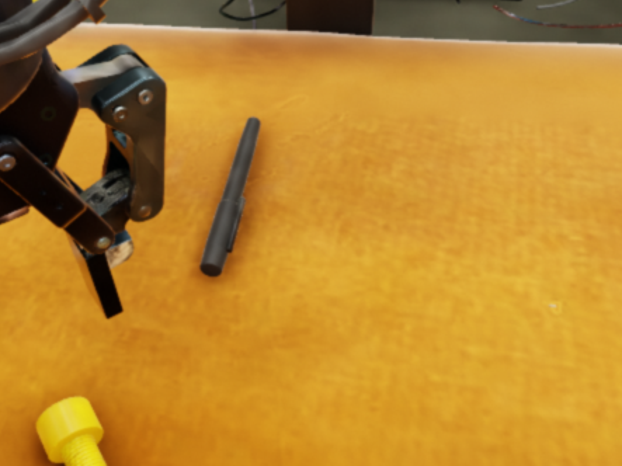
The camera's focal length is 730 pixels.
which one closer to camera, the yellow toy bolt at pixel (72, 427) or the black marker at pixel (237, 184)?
yellow toy bolt
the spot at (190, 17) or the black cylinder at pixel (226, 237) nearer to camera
black cylinder at pixel (226, 237)
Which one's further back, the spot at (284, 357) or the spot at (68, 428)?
spot at (284, 357)
